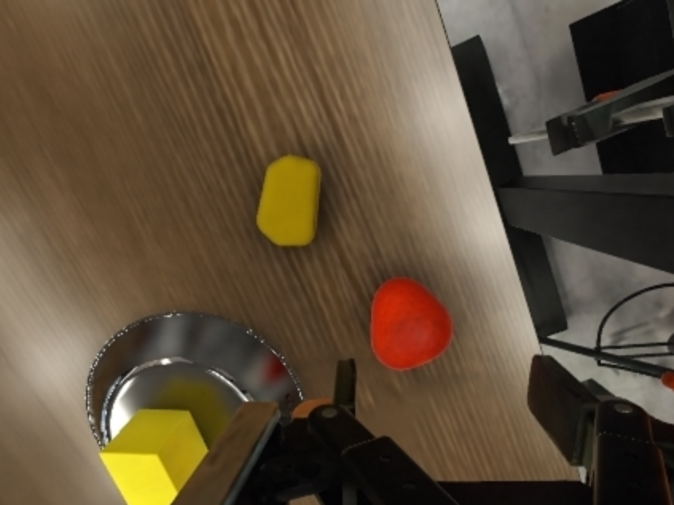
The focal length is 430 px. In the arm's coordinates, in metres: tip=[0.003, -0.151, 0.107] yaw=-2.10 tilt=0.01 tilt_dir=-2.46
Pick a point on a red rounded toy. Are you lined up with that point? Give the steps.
Red rounded toy: pixel (416, 324)
Where the gripper would land: (425, 340)
Error right in the picture ~ -0.004 m
Error up in the picture ~ 0.007 m
Picture right, in the arm's axes = (cos(yaw), sin(yaw)) = (cos(-2.10), sin(-2.10)) = (-0.505, -0.863)
Picture up, in the arm's axes = (-sin(yaw), cos(yaw)) = (0.863, -0.505)
Move = error right * picture right + error up * picture up = -0.004 * (-0.505, -0.863) + 0.007 * (0.863, -0.505) = (0.008, 0.000) m
Goal = tip + move = (0.003, -0.151) + (0.008, 0.000) = (0.011, -0.151) m
Length of the move = sqrt(0.008**2 + 0.000**2) = 0.008 m
Lined up (within 0.02 m)? 0.008 < 0.02, so yes
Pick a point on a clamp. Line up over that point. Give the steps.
Clamp: pixel (598, 117)
Where the gripper would land: (425, 340)
Error right in the picture ~ 0.108 m
Error up in the picture ~ 0.100 m
Picture right, in the arm's axes = (cos(yaw), sin(yaw)) = (cos(-2.10), sin(-2.10)) = (-0.505, -0.863)
Picture up, in the arm's axes = (-sin(yaw), cos(yaw)) = (0.863, -0.505)
Move = error right * picture right + error up * picture up = 0.108 * (-0.505, -0.863) + 0.100 * (0.863, -0.505) = (0.032, -0.144) m
Goal = tip + move = (0.003, -0.151) + (0.032, -0.144) = (0.035, -0.295) m
Length of the move = sqrt(0.032**2 + (-0.144)**2) = 0.148 m
Lined up before the move (within 0.02 m)? 0.148 >= 0.02, so no
